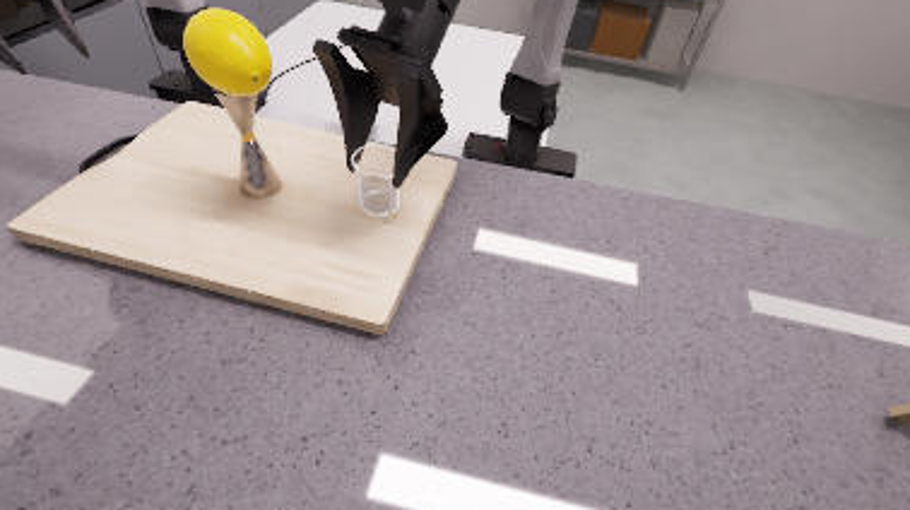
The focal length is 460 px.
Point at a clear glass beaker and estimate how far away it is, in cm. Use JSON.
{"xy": [379, 169], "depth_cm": 48.9}
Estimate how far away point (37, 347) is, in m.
0.375
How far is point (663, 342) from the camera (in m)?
0.446
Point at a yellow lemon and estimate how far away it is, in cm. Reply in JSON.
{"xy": [210, 39], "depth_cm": 37.5}
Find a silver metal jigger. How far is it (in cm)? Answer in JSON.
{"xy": [261, 179], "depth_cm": 48.9}
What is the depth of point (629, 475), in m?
0.354
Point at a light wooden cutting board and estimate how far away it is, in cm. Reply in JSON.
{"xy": [220, 239], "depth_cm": 45.2}
